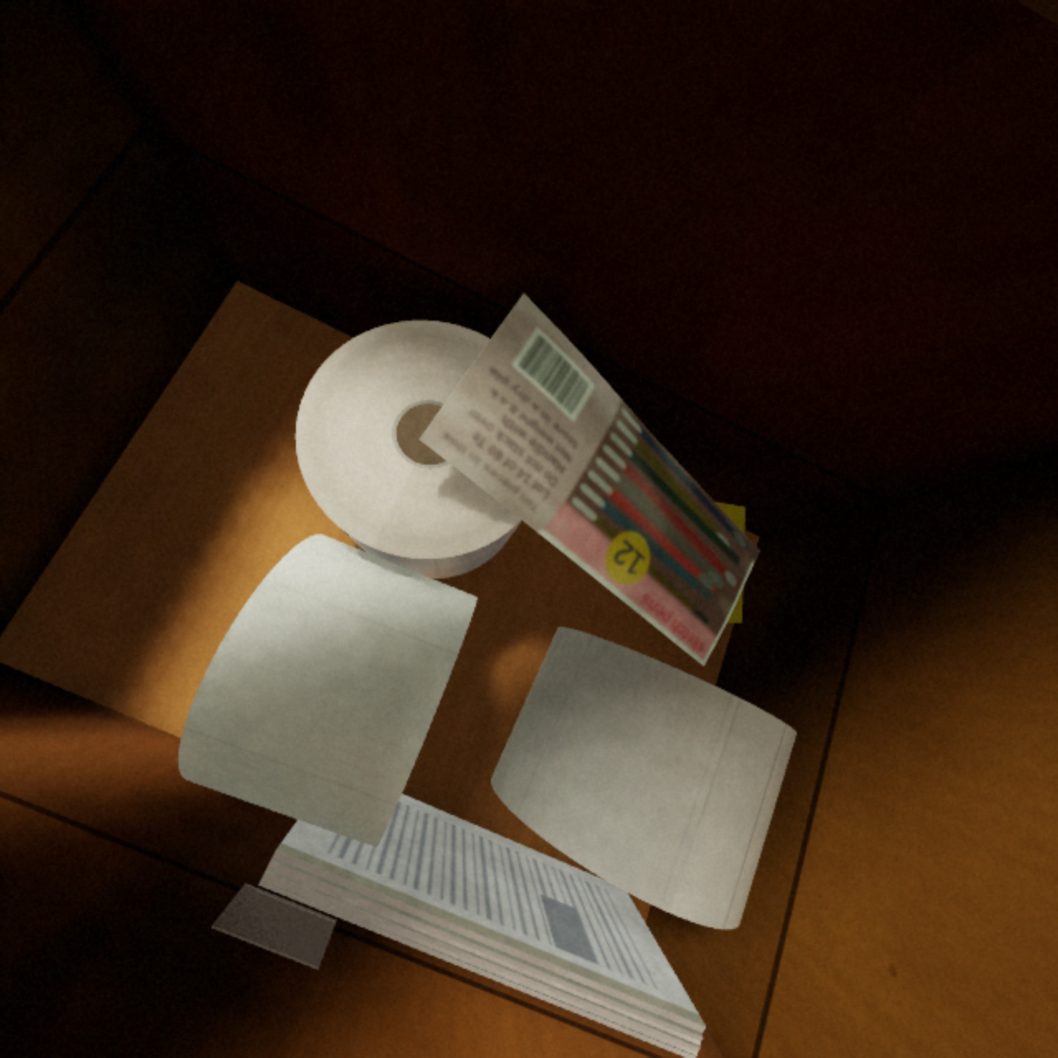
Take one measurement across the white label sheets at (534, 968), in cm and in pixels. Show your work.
Real size ≈ 15.3 cm
Edges: (270, 861), (702, 1037)
Apparent size = √((702 − 270)² + (1037 − 861)²) = 466 px
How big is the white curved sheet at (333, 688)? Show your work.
Real size ≈ 6.8 cm
Edges: (220, 643), (429, 727)
Apparent size = √((429 − 220)² + (727 − 643)²) = 225 px
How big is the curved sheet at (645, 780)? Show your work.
Real size ≈ 6.8 cm
Edges: (603, 877), (692, 676)
Apparent size = √((692 − 603)² + (877 − 676)²) = 220 px
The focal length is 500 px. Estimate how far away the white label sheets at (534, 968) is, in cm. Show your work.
Depth = focal length × real size ÷ apparent size = 500 × 15.3 ÷ 466 = 16.4 cm
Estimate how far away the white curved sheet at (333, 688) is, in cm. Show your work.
Depth = focal length × real size ÷ apparent size = 500 × 6.8 ÷ 225 = 15.1 cm
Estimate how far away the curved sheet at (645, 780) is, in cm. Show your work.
Depth = focal length × real size ÷ apparent size = 500 × 6.8 ÷ 220 = 15.5 cm
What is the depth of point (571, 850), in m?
0.157
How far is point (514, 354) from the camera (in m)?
0.179
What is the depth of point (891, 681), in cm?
17.2
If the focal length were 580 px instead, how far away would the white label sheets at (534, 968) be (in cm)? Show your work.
Depth = focal length × real size ÷ apparent size = 580 × 15.3 ÷ 466 = 19.0 cm
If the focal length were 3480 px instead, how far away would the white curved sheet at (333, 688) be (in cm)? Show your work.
Depth = focal length × real size ÷ apparent size = 3480 × 6.8 ÷ 225 = 105.2 cm
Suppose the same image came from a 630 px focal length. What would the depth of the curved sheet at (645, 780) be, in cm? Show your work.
Depth = focal length × real size ÷ apparent size = 630 × 6.8 ÷ 220 = 19.5 cm
